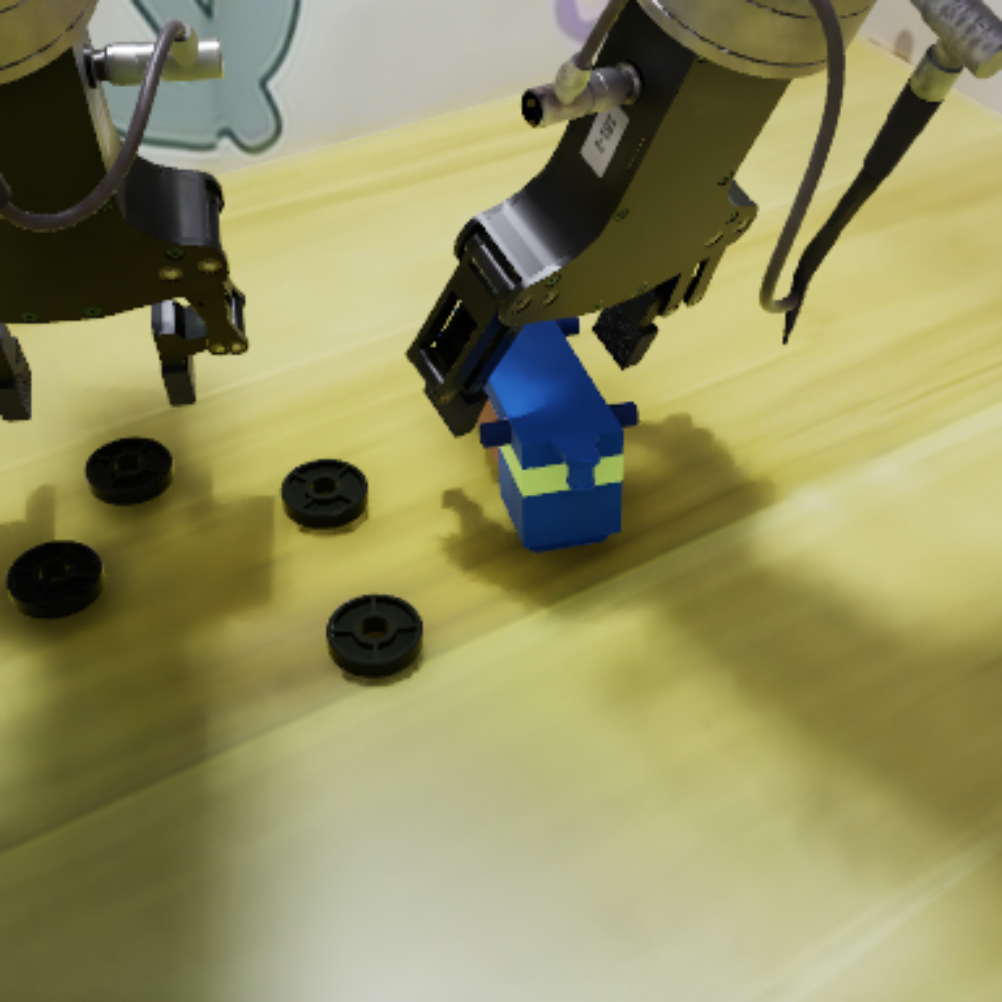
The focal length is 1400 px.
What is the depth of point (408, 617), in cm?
39.5
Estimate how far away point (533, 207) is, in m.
0.360
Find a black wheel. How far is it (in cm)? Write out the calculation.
Pixel: (48, 598)
Opposite edges: (5, 579), (103, 579)
Size in pixels = 103 − 5 = 98 px
Real size ≈ 2.8 cm
Depth = focal length × real size ÷ size in pixels = 1400 × 2.8 ÷ 98 = 40.0 cm
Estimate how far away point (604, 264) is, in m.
0.367
